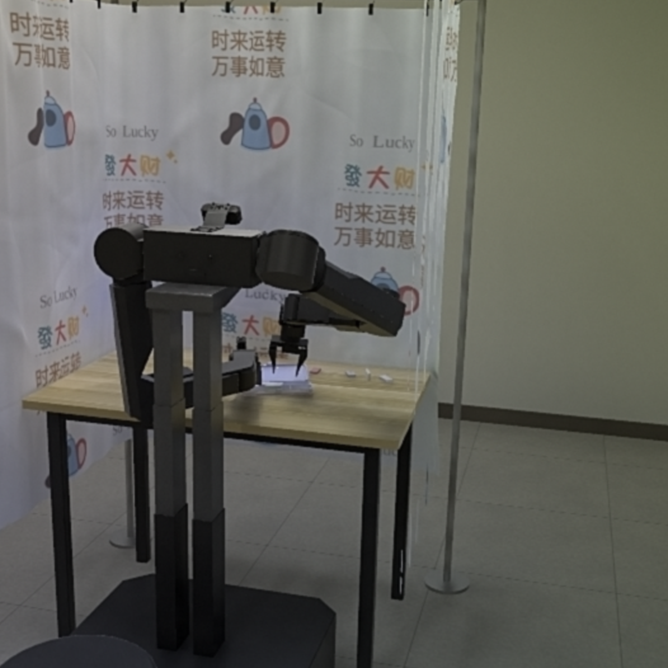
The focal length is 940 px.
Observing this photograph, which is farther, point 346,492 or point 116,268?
point 346,492

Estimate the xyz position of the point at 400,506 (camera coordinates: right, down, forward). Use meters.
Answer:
(0.207, 0.535, 2.905)

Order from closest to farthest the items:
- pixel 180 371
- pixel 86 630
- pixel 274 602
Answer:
pixel 180 371, pixel 86 630, pixel 274 602

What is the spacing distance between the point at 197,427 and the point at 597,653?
4.681ft

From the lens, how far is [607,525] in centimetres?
355.4

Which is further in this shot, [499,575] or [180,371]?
[499,575]

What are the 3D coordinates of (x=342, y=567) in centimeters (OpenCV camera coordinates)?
(2.8, 79.3, 318.6)

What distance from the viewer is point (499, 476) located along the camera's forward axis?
3998mm

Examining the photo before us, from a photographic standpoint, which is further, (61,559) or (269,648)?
(61,559)

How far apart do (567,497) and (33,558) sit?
6.765ft

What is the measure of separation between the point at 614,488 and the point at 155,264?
2500 millimetres

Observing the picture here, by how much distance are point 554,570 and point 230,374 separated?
1497mm

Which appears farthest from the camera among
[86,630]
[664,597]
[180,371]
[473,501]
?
[473,501]

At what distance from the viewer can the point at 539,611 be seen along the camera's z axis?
2.93m

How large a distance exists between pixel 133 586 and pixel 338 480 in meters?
1.48

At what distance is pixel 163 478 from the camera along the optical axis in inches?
84.89

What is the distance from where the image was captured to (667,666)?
8.701ft

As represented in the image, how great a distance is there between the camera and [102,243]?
2.18m

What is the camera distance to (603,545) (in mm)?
3386

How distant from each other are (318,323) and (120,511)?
154.2cm

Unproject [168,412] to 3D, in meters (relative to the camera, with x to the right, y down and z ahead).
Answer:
(-0.372, 0.176, 2.115)

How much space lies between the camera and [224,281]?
2.11 metres

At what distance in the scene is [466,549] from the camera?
3334 mm
